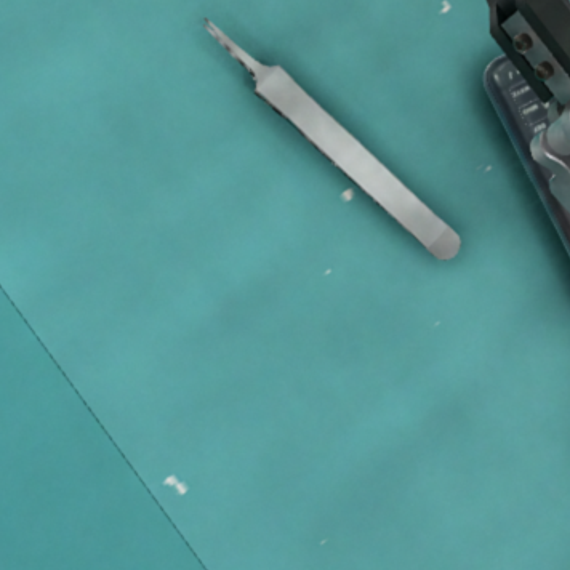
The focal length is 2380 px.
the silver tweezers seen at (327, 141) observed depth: 90.6 centimetres
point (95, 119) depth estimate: 91.9 centimetres
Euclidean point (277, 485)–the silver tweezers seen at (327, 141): 13.3 centimetres
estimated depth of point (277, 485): 90.8 centimetres
